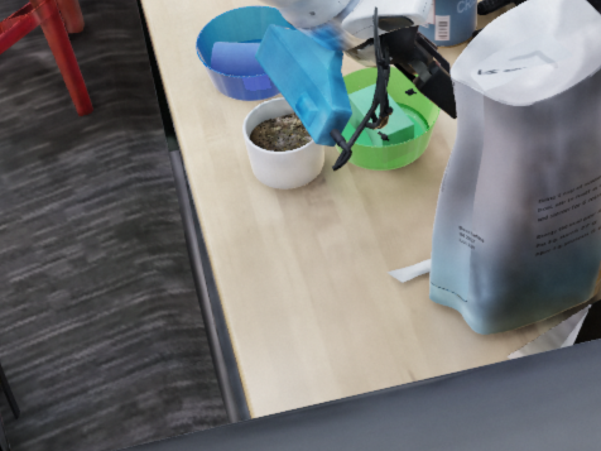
Of pixel (563, 250) and pixel (448, 153), the more distant from the viewpoint is pixel (448, 153).
Comparing how far the white round container at pixel (268, 163) and pixel (73, 372) are from the camera, the farther is pixel (73, 372).
Looking at pixel (263, 246) and pixel (6, 292), what sits nearer the lens is pixel (263, 246).
The distance between the camera and pixel (207, 186) comes out to 1.28 meters.
